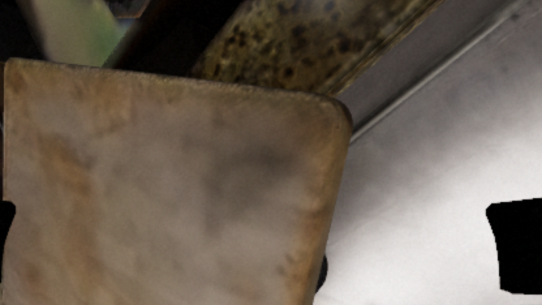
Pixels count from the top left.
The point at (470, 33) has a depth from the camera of 31.9 centimeters.
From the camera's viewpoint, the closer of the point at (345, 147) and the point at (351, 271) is the point at (345, 147).
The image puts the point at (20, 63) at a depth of 32.4 centimeters.
